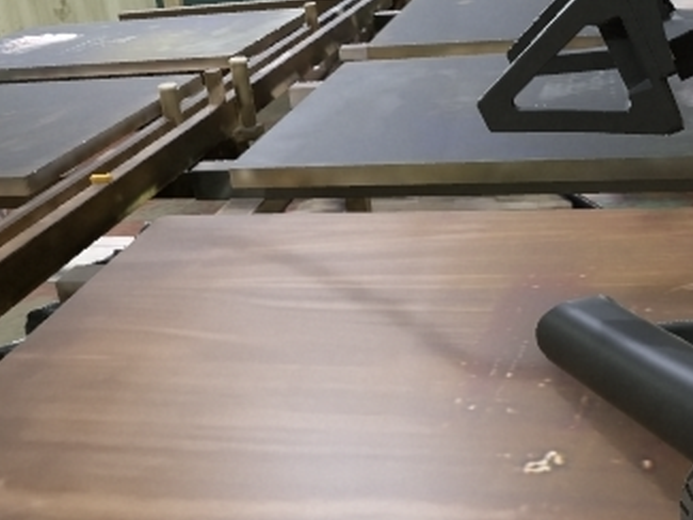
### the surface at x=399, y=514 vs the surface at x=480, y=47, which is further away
The surface at x=480, y=47

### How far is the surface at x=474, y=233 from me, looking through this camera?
Around 23.6 inches

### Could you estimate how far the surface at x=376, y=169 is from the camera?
Around 29.9 inches

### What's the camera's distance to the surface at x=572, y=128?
Around 13.7 inches

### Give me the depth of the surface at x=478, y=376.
Around 17.5 inches

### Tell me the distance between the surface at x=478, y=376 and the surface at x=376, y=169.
Around 13.6 inches

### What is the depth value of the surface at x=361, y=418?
Around 16.8 inches

